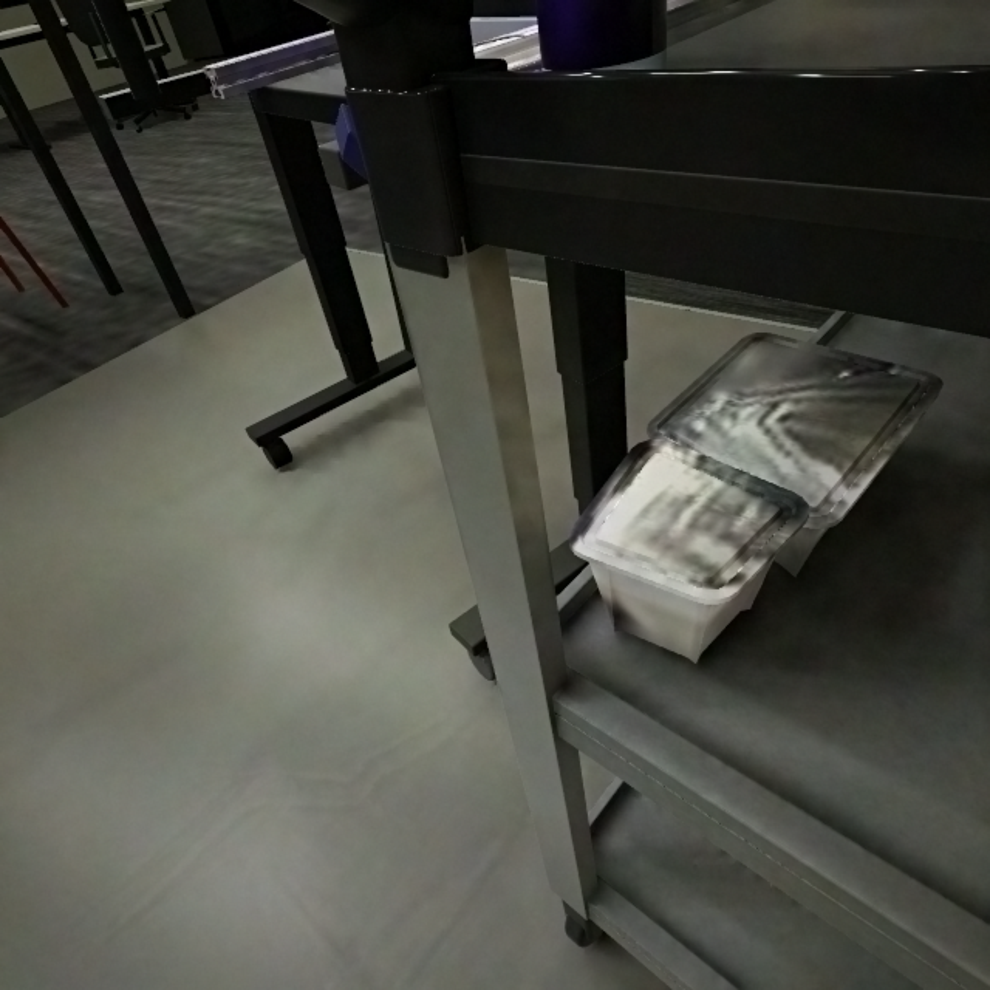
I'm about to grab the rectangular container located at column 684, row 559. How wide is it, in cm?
12.8 cm
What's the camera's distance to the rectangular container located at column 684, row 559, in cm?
40.3 cm
